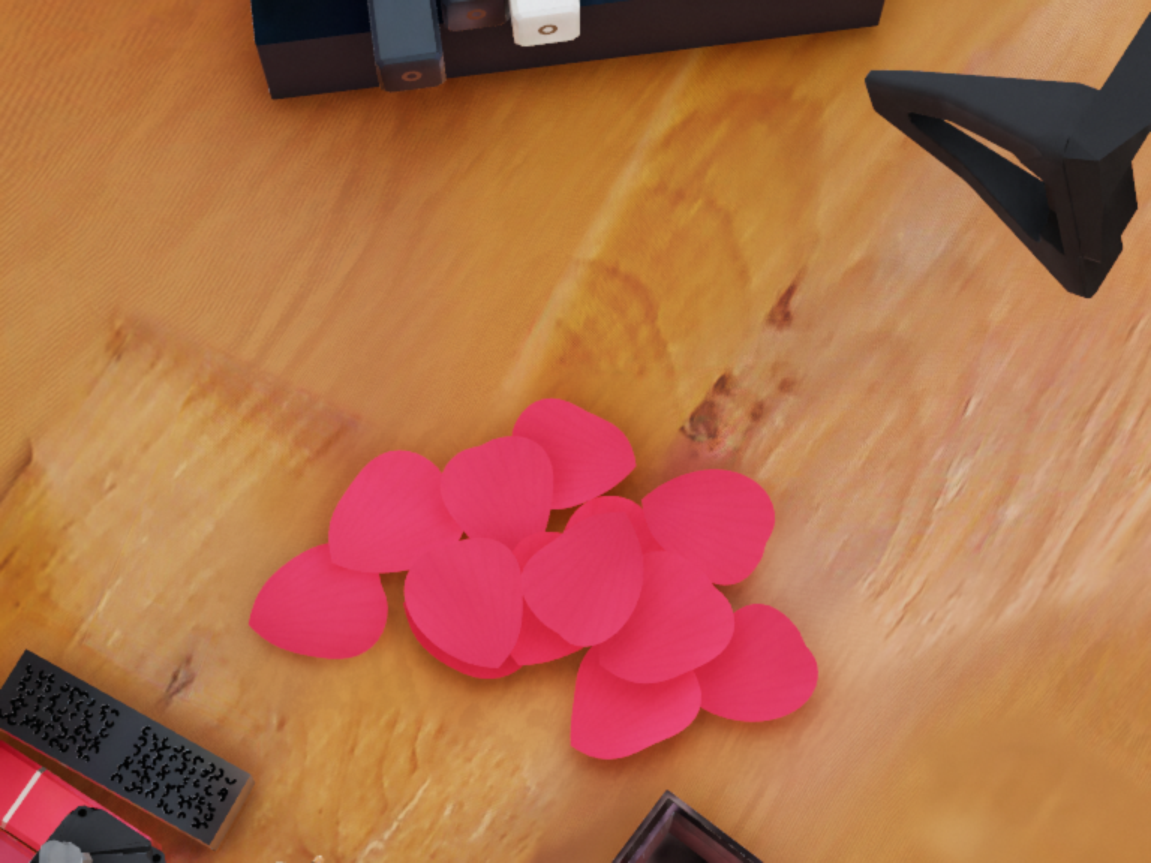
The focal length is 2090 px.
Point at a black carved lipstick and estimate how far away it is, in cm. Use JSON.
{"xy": [192, 784], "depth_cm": 59.0}
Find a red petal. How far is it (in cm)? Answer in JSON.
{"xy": [606, 547], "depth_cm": 62.0}
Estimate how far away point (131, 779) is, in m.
0.589
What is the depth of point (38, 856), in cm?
48.2
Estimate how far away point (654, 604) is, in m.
0.623
